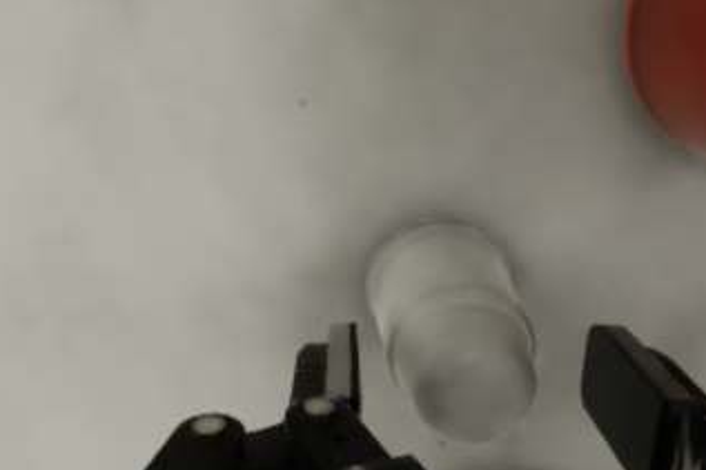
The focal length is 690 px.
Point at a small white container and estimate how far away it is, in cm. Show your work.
Pixel: (437, 335)
Edge pixels: (386, 354), (521, 309)
Apparent size = sqrt((521 - 386)^2 + (354 - 309)^2) = 142 px
True size ≈ 3.5 cm
Depth = focal length * true size / apparent size = 690 * 3.5 / 142 = 17.0 cm
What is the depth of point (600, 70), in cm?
19.8
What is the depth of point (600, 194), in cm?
21.0
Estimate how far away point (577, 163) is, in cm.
20.7
